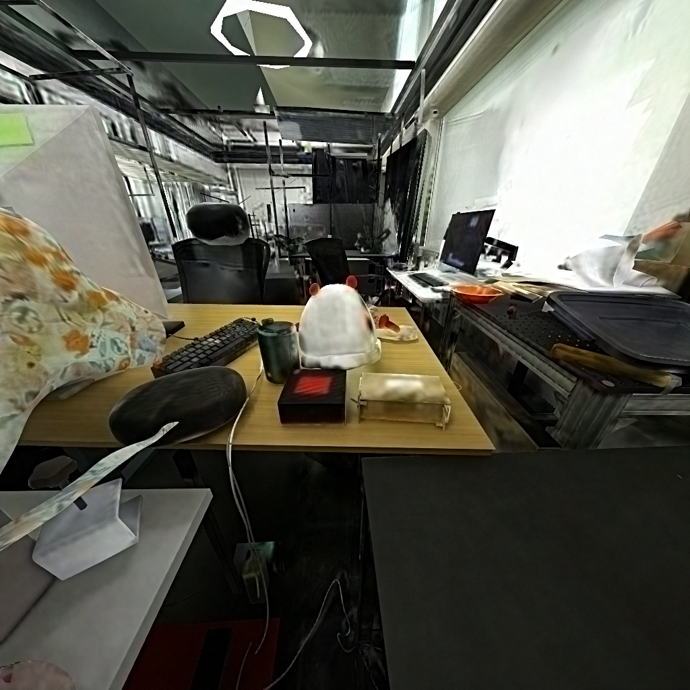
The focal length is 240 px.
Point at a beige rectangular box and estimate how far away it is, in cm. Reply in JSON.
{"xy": [431, 392], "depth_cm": 45.4}
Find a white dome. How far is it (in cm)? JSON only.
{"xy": [337, 341], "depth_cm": 50.7}
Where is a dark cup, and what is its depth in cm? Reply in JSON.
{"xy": [273, 337], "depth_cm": 49.1}
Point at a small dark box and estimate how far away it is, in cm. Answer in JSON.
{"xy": [297, 401], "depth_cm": 41.9}
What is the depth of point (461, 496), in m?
0.349
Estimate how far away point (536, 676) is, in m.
0.210
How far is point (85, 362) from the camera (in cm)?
21.4
